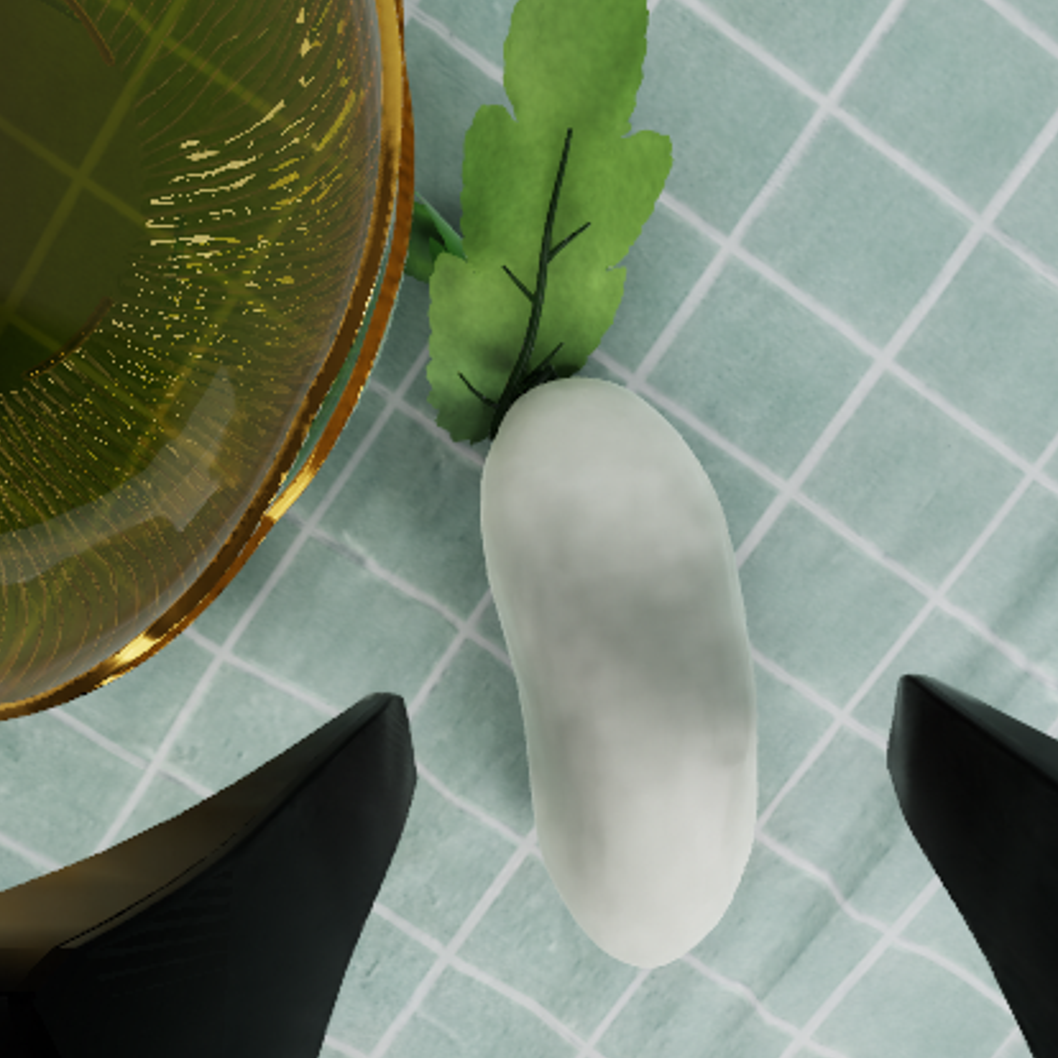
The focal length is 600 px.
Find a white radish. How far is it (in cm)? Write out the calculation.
Location: (632, 530)
Endpoints: (510, 26), (656, 968)
Span in the image = sqrt((656 - 510)**2 + (968 - 26)**2) = 953 px
True span ~ 16.2 cm
Distance from the camera = focal length * true span / span in the image = 600 * 16.2 / 953 = 10.2 cm
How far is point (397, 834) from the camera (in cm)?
10.9
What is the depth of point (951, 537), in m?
0.153
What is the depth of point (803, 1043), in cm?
16.8
